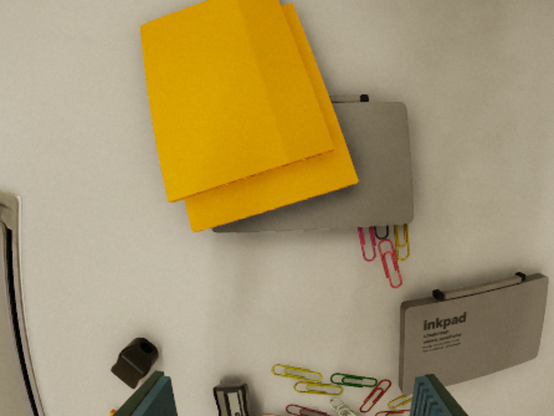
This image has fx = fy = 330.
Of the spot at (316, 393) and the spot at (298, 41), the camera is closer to the spot at (298, 41).
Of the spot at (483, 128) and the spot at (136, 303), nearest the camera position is the spot at (483, 128).
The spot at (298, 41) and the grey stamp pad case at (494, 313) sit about 181 millimeters from each other.
